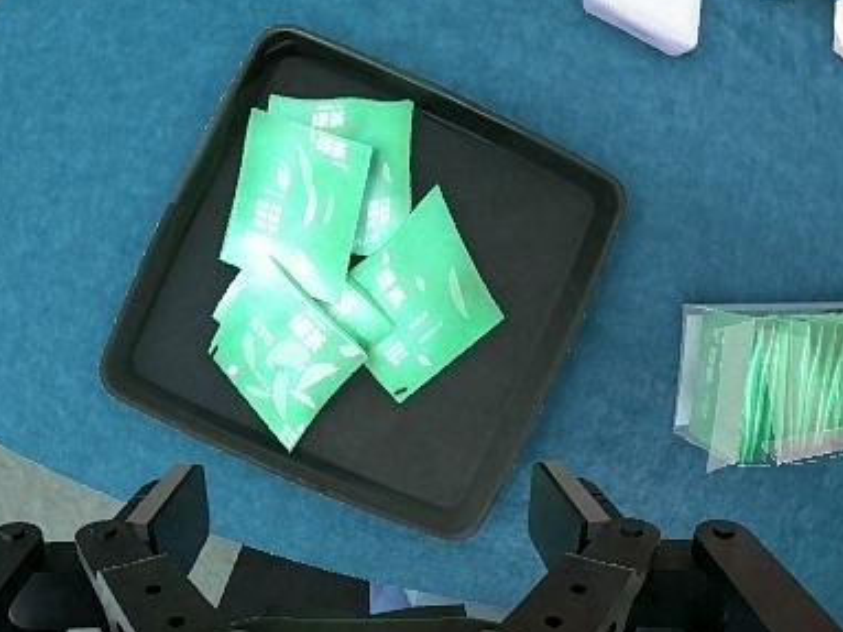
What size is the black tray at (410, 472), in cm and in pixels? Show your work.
True span ~ 28.5 cm
Edge pixels: (172, 195), (558, 373)
Span in pixels = sqrt((558 - 172)**2 + (373 - 195)**2) = 425 px
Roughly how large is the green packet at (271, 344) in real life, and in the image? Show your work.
True span ~ 9.1 cm
Edge pixels: (231, 304), (327, 400)
Span in pixels = sqrt((327 - 231)**2 + (400 - 304)**2) = 136 px
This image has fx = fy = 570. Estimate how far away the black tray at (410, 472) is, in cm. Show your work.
Depth = focal length * true span / span in pixels = 570 * 28.5 / 425 = 38.2 cm
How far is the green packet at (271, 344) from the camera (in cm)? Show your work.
Depth = focal length * true span / span in pixels = 570 * 9.1 / 136 = 38.1 cm
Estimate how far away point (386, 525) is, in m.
0.399
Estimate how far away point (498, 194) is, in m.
0.380
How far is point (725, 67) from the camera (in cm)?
37.8
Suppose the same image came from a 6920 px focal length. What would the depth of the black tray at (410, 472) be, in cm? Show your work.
Depth = focal length * true span / span in pixels = 6920 * 28.5 / 425 = 464.0 cm
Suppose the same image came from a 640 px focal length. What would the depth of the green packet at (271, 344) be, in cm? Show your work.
Depth = focal length * true span / span in pixels = 640 * 9.1 / 136 = 42.8 cm
